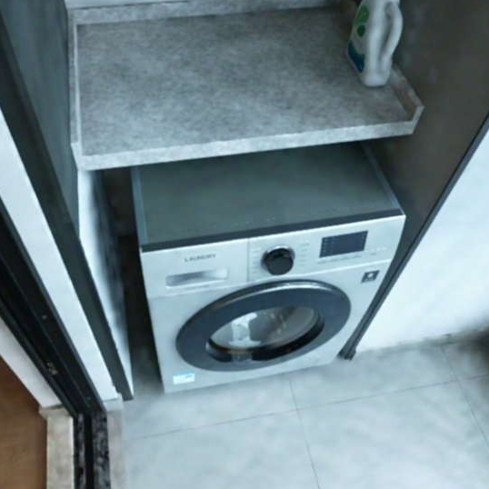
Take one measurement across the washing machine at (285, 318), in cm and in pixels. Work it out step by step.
Physical size ≈ 47.1 cm
Endpoints: (176, 350), (349, 300)
Apparent size = √((349 − 176)² + (350 − 300)²) = 180 px
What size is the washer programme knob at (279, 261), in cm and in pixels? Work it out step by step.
Physical size ≈ 6.4 cm
Endpoints: (266, 268), (292, 255)
Apparent size = √((292 − 266)² + (268 − 255)²) = 29 px
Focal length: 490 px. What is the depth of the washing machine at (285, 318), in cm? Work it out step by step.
Distance = focal length × physical size ÷ apparent size = 490 × 47.1 ÷ 180 = 128.2 cm
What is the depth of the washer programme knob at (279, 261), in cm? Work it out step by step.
Distance = focal length × physical size ÷ apparent size = 490 × 6.4 ÷ 29 = 108.1 cm
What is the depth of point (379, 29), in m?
1.107
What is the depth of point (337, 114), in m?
1.124
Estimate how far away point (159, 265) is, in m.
1.044
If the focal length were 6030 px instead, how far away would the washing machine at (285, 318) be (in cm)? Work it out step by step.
Distance = focal length × physical size ÷ apparent size = 6030 × 47.1 ÷ 180 = 1577.8 cm
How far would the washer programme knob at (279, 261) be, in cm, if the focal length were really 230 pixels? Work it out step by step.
Distance = focal length × physical size ÷ apparent size = 230 × 6.4 ÷ 29 = 50.8 cm
